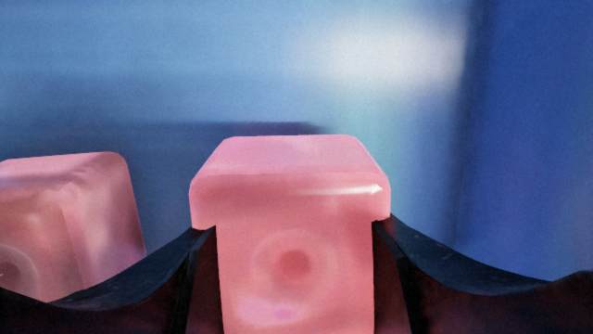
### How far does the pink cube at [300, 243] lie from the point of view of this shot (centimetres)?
11.7

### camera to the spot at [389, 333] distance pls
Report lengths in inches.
4.0

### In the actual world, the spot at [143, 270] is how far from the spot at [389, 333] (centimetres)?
6.3

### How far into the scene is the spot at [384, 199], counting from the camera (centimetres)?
11.3

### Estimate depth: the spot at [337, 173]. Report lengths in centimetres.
11.2

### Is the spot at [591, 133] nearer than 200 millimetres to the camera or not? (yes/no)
Yes.

